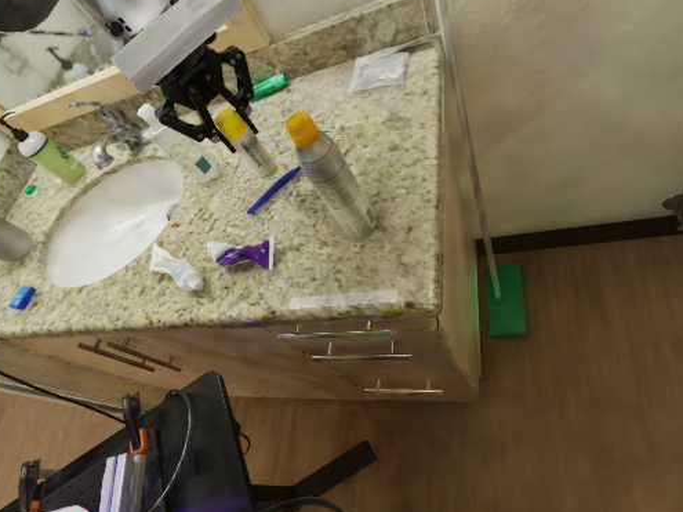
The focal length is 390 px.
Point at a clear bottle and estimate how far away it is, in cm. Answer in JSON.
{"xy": [196, 169], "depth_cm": 75.4}
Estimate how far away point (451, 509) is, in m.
1.096
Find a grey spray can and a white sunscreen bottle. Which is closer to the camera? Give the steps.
Grey spray can: at (344, 196), depth: about 50.0 cm
White sunscreen bottle: at (262, 164), depth: about 59.3 cm
Depths: 50.0 < 59.3
Answer: grey spray can
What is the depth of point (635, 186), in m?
1.048
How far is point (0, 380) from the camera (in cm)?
106.7
